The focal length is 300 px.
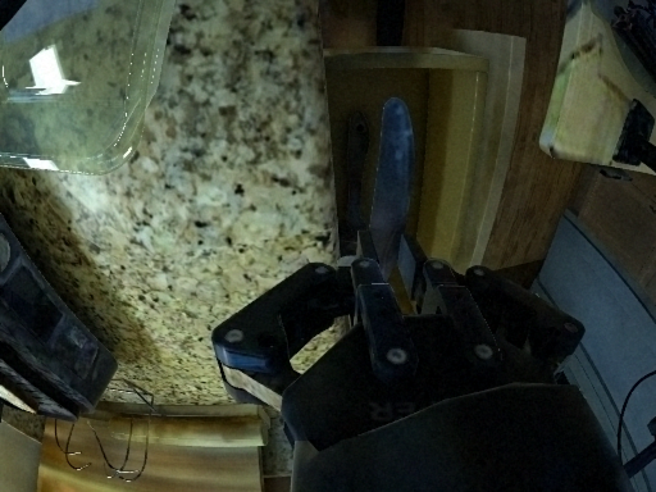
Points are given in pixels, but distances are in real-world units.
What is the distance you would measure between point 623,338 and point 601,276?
14.75 inches

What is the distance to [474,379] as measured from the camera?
7.0 centimetres

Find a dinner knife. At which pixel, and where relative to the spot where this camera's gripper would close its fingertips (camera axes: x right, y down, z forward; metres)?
(399, 132), offset (0.002, -0.055, -0.037)

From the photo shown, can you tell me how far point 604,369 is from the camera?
3.760 feet

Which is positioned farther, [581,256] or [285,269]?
[581,256]

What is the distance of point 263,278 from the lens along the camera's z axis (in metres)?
0.230

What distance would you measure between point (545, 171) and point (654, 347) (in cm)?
109.5

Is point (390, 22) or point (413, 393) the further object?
point (390, 22)

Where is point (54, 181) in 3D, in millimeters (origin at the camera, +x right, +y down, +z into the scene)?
(-191, -45, 148)

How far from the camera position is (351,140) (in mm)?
337

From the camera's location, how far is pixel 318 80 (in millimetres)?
147

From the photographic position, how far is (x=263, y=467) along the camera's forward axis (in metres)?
0.365

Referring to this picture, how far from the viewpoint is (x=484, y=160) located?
26.0 cm

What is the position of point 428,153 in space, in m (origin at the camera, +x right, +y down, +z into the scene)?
(0.129, -0.119, 0.362)

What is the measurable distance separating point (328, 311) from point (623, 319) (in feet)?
5.965

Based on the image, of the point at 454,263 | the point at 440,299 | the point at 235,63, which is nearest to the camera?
the point at 440,299

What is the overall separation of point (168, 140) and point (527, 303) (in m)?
0.195

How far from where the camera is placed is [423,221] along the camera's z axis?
1.385ft
